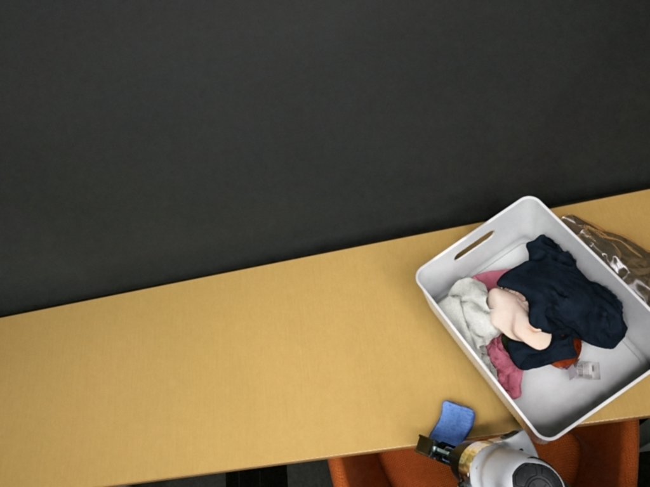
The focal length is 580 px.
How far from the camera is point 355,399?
47.92 inches

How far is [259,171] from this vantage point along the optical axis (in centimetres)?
114.1

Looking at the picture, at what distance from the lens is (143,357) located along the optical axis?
1390 mm

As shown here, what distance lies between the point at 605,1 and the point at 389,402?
2.666ft

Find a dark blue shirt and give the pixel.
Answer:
(588,321)

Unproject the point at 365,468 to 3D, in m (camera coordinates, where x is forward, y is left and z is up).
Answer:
(1.367, -0.095, -0.530)

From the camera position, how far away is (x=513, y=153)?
1165mm

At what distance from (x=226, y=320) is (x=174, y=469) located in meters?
0.34

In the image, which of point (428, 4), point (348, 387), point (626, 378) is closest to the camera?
point (428, 4)

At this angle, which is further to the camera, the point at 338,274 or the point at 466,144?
the point at 338,274

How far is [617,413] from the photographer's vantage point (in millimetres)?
1082

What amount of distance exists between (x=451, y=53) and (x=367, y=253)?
561mm

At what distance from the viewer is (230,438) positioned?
4.101 ft

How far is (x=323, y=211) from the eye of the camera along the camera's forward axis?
1298mm

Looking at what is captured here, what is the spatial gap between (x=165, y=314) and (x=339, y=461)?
54.1 cm

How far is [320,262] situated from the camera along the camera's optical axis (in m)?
1.38

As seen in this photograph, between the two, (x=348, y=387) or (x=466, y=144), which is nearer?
(x=466, y=144)

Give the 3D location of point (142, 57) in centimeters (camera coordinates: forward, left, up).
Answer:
(86.0, 27.0, 27.5)
